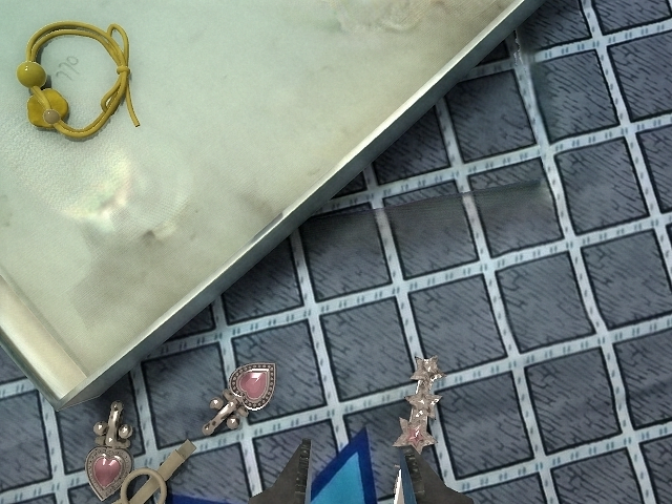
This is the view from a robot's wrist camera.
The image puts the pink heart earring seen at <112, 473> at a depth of 213 mm.
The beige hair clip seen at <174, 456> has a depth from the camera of 212 mm.
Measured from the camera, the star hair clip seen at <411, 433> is 211 mm away.
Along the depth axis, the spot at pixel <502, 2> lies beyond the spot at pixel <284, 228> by 31 mm.
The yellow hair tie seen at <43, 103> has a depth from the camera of 228 mm.
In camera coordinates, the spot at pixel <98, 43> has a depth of 237 mm.
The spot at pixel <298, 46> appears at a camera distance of 237 mm.
